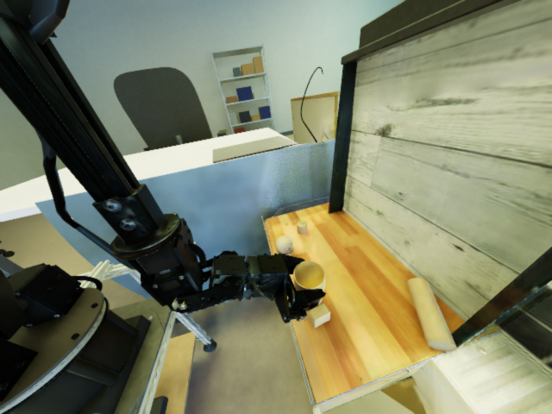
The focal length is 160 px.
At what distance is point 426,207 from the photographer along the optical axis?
254mm

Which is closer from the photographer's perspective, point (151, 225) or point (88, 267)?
point (151, 225)

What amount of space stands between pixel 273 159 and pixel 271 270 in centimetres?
40.4

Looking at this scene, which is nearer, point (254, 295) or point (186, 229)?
point (186, 229)

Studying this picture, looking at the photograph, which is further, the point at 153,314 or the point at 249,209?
the point at 249,209

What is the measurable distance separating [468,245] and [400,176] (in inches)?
5.18

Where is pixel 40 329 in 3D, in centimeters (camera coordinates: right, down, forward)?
(-22.6, 11.8, 15.4)

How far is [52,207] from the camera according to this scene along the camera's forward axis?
17.58 inches

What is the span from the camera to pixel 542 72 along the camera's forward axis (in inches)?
5.28

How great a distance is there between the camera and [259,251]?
2.312ft

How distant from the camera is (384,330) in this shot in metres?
0.246

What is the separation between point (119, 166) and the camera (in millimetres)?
110

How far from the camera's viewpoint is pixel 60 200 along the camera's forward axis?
0.379 ft

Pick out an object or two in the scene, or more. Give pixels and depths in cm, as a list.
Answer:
- long cylinder (435, 321): 22.3 cm

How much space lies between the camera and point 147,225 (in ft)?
0.391

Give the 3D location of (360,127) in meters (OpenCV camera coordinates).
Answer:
(0.181, -0.172, 0.348)

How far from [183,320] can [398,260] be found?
65.9cm

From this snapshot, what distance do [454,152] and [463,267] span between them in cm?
16.0
